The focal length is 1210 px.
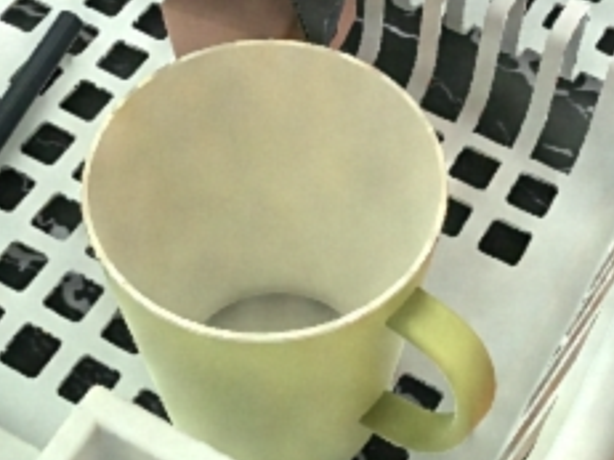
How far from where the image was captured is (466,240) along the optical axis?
400 millimetres

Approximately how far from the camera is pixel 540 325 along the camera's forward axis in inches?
15.06

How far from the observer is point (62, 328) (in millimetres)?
383

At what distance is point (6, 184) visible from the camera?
0.425m

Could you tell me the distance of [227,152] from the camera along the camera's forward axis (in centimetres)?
32.9

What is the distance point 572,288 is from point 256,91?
0.444 ft

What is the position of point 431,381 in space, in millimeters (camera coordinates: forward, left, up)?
(373, -39, -47)

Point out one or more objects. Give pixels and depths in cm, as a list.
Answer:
- light green mug (275, 320): 38.1 cm
- black pen (11, 113): 41.9 cm

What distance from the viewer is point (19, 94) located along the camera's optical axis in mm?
423

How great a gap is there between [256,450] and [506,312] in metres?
0.105

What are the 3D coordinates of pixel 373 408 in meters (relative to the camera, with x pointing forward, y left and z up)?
(0.326, -0.018, -0.048)

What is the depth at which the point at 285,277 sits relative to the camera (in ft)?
1.243

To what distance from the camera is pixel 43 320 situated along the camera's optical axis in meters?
0.385
